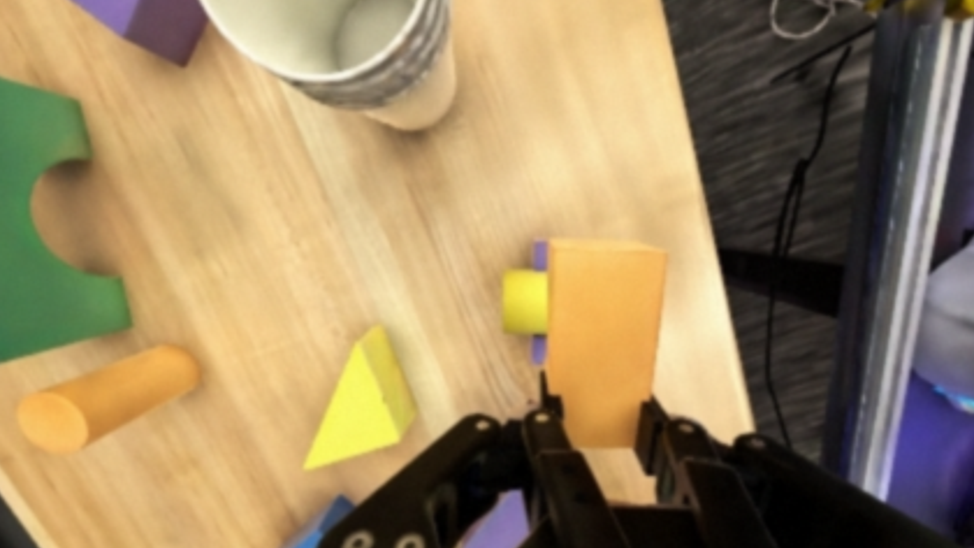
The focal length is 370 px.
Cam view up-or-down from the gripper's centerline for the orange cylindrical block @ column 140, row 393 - Down
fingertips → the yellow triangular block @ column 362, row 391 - 15 cm
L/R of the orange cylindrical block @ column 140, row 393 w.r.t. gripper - Left
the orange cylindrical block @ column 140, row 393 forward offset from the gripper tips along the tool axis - 5 cm
